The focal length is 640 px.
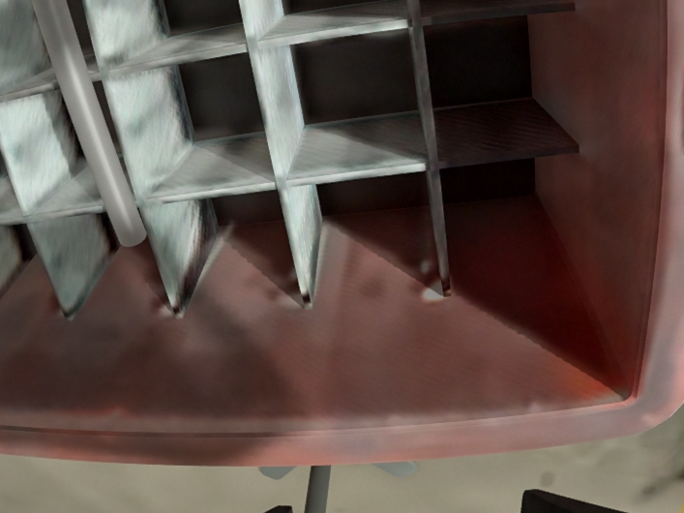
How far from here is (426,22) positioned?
16.7 cm

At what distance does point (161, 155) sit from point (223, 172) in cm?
2.5

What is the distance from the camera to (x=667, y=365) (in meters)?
0.149

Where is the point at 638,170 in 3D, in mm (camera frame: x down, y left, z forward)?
(-19, -68, 135)

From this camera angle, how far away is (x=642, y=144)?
0.425 ft

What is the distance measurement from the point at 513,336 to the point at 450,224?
0.071 m

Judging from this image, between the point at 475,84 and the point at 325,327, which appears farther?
the point at 475,84

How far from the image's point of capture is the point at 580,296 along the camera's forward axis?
0.197m

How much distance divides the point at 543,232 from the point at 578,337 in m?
0.060

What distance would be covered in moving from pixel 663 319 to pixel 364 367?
87mm

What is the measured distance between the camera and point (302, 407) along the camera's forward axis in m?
0.178

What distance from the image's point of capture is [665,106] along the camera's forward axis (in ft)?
0.379

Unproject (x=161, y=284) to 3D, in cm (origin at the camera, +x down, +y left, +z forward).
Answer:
(1.1, 7.1, 24.4)

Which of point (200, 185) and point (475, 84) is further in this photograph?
point (475, 84)

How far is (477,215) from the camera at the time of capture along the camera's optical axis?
0.250 meters

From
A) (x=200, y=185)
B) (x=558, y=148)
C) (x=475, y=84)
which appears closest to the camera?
(x=558, y=148)

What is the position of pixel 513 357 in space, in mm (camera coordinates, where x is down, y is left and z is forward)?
(30, -50, 181)

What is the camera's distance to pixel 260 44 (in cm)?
17.3

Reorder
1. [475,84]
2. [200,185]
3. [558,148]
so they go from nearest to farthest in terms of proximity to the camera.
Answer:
[558,148] < [200,185] < [475,84]

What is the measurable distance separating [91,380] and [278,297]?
7.2 centimetres

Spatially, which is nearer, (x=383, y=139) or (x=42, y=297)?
(x=383, y=139)

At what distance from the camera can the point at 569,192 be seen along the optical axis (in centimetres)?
20.2

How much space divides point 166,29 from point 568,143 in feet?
0.498
